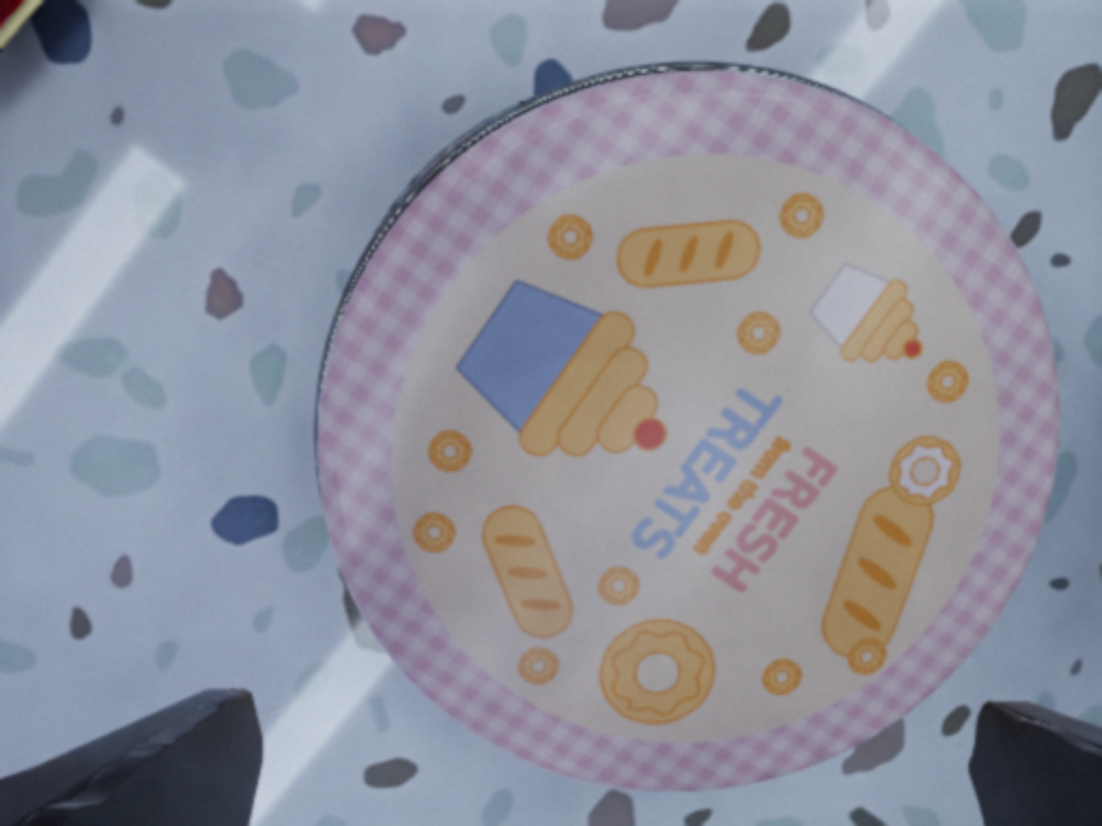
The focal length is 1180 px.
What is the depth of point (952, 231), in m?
0.202
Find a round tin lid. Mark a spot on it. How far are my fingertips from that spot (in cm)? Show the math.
Where the fingertips would meet: at (611, 686), depth: about 13.7 cm
Round tin lid: at (689, 530), depth: about 21.1 cm
Ahead = object depth - fingertip depth = 21.1 - 13.7 = 7.4 cm
Right of the fingertips: about 1.8 cm
Down from the fingertips: about -1.1 cm
Distance = sqrt(ahead^2 + right^2 + down^2) = sqrt(7.4^2 + 1.8^2 + (-1.1)^2) = 7.7 cm
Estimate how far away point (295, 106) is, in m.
0.257
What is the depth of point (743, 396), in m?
0.205
